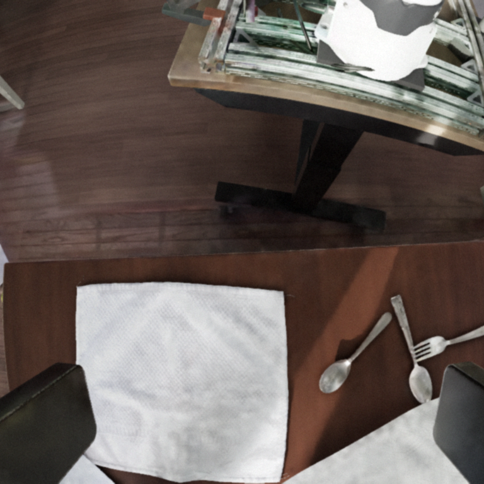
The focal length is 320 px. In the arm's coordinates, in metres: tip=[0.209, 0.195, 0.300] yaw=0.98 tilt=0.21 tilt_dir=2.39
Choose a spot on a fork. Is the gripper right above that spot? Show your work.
Fork: at (437, 343)
Going straight down, the gripper lands at: (255, 320)
Offset right in the image ≈ 0.256 m
Offset up in the image ≈ -0.045 m
Image right, in the arm's axes = (cos(yaw), sin(yaw)) = (cos(0.98), sin(0.98)) = (0.557, 0.830)
Image up, in the arm's axes = (-sin(yaw), cos(yaw)) = (-0.830, 0.557)
Move = offset right × image right + offset up × image up = 0.256 × (0.557, 0.830) + (-0.045) × (-0.830, 0.557) = (0.180, 0.187) m
New position = tip + move = (0.209, 0.195) + (0.180, 0.187) = (0.389, 0.382) m
Distance to move = √(0.180² + 0.187²) = 0.260 m
Lined up (within 0.02 m)? 0.260 ≥ 0.02, so no
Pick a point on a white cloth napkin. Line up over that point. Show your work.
White cloth napkin: at (192, 383)
Going straight down, the gripper lands at: (255, 320)
Offset right in the image ≈ -0.080 m
Offset up in the image ≈ -0.084 m
Image right, in the arm's axes = (cos(yaw), sin(yaw)) = (cos(0.98), sin(0.98)) = (0.557, 0.830)
Image up, in the arm's axes = (-sin(yaw), cos(yaw)) = (-0.830, 0.557)
Move = offset right × image right + offset up × image up = -0.080 × (0.557, 0.830) + (-0.084) × (-0.830, 0.557) = (0.025, -0.113) m
New position = tip + move = (0.209, 0.195) + (0.025, -0.113) = (0.234, 0.082) m
Distance to move = √(0.025² + (-0.113)²) = 0.116 m
Lined up already (within 0.02 m)? 0.116 ≥ 0.02, so no
